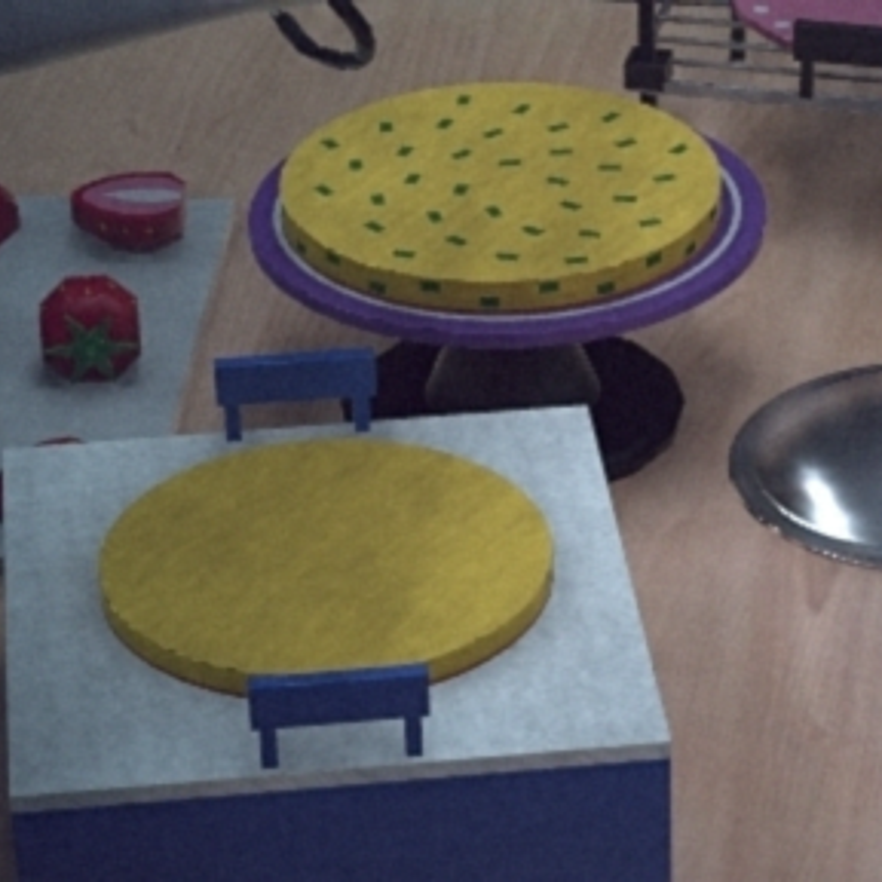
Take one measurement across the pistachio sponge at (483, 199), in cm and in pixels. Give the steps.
Actual size: about 15.4 cm
Opposite edges: (282, 199), (722, 199)
Apparent size = 722 - 282 = 440 px
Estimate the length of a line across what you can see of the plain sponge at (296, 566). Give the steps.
Actual size: about 13.9 cm
Opposite edges: (98, 580), (550, 550)
Apparent size = sqrt((550 - 98)^2 + (580 - 550)^2) = 453 px
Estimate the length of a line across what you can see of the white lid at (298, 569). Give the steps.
Actual size: about 19.1 cm
Opposite edges: (6, 594), (621, 543)
Apparent size = sqrt((621 - 6)^2 + (594 - 543)^2) = 617 px
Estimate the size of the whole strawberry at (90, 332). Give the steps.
Actual size: about 3.9 cm
Opposite edges: (90, 275), (90, 382)
Apparent size = 382 - 275 = 107 px
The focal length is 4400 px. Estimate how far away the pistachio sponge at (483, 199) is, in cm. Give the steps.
Depth = focal length * actual size / apparent size = 4400 * 15.4 / 440 = 154.0 cm
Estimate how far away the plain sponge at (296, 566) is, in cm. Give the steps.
Depth = focal length * actual size / apparent size = 4400 * 13.9 / 453 = 135.0 cm
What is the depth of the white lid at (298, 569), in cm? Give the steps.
Depth = focal length * actual size / apparent size = 4400 * 19.1 / 617 = 136.2 cm
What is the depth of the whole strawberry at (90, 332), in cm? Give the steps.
Depth = focal length * actual size / apparent size = 4400 * 3.9 / 107 = 160.4 cm
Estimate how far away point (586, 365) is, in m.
1.593
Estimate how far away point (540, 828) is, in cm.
129.5
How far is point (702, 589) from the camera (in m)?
1.502
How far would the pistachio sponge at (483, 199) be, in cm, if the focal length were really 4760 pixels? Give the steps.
Depth = focal length * actual size / apparent size = 4760 * 15.4 / 440 = 166.6 cm
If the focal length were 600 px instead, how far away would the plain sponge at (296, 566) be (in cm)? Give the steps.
Depth = focal length * actual size / apparent size = 600 * 13.9 / 453 = 18.4 cm
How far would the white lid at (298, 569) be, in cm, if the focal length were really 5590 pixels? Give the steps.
Depth = focal length * actual size / apparent size = 5590 * 19.1 / 617 = 173.0 cm
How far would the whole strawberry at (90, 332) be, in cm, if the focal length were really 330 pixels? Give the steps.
Depth = focal length * actual size / apparent size = 330 * 3.9 / 107 = 12.0 cm
